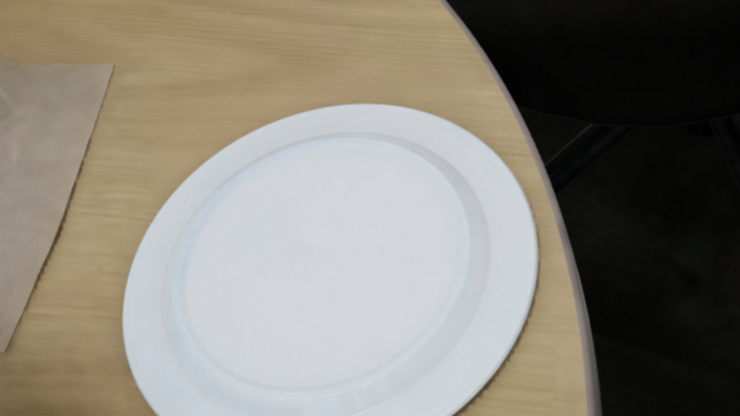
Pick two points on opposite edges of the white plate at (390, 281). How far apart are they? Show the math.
True span ≈ 18.8 cm
Opposite edges: (137, 384), (523, 190)
Apparent span = √((523 − 137)² + (384 − 190)²) = 432 px
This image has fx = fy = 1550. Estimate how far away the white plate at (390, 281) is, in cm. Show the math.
Distance = focal length × true span ÷ apparent span = 1550 × 18.8 ÷ 432 = 67.5 cm
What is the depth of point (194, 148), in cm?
74.1
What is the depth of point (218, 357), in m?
0.661
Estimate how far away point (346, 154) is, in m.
0.704
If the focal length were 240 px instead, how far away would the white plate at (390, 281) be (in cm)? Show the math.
Distance = focal length × true span ÷ apparent span = 240 × 18.8 ÷ 432 = 10.4 cm
